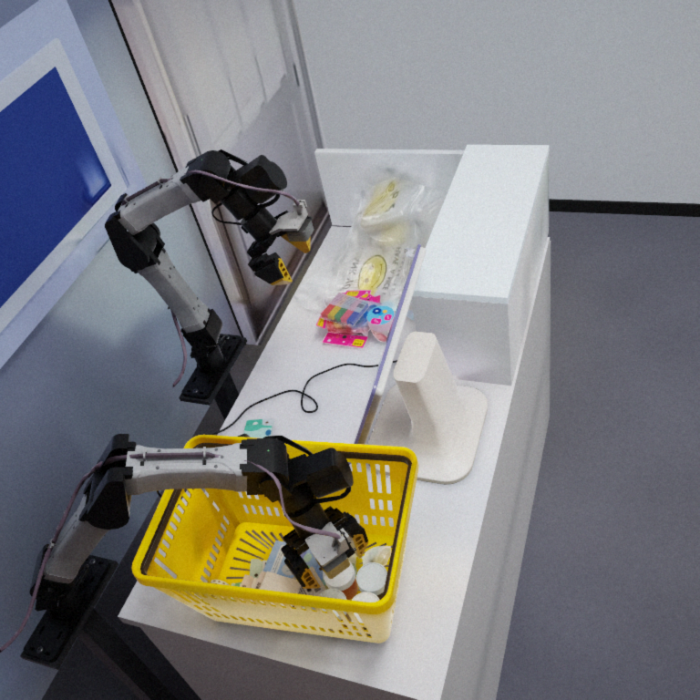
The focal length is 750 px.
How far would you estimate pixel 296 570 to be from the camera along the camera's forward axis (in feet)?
3.969

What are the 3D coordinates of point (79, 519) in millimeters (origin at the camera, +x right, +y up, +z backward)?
(-419, -263, -1156)

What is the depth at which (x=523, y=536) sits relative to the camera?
2.066 meters

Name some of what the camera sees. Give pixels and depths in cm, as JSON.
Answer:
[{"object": "rainbow striped packet", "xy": [348, 305], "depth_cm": 175.7}, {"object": "yellow basket", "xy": [187, 552], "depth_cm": 129.8}, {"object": "white monitor", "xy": [432, 404], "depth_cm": 138.6}]

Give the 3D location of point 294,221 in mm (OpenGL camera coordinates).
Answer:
(-104, 244, -1411)

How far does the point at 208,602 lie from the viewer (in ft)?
3.965

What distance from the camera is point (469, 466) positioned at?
1.444 metres

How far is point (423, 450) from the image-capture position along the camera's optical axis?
146.3 centimetres

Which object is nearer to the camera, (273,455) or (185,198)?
(273,455)

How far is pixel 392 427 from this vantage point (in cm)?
154.1

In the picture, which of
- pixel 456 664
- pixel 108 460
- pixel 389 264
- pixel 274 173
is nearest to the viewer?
pixel 108 460

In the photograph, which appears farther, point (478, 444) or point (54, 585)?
point (478, 444)

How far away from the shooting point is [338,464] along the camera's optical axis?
46.06 inches

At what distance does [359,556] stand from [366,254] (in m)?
0.865

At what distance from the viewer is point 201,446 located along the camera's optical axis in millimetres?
1338

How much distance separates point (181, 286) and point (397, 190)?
2.072 feet

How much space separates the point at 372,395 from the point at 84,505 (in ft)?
1.598

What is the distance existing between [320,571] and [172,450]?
1.210 feet
